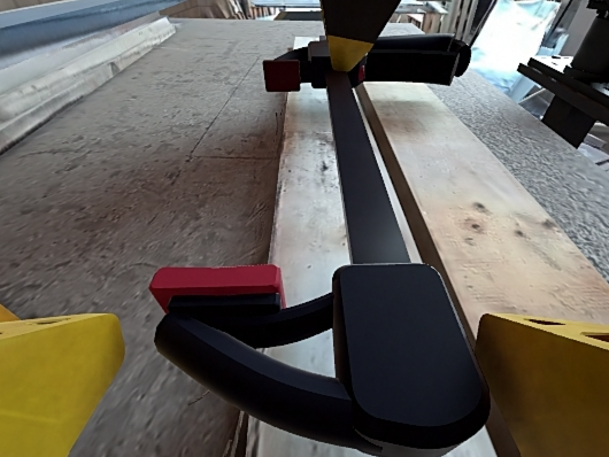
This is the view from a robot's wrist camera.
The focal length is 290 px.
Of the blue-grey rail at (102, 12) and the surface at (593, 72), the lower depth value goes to the surface at (593, 72).
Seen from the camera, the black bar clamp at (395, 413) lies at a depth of 2.2 in.
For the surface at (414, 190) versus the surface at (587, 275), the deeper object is the surface at (414, 190).
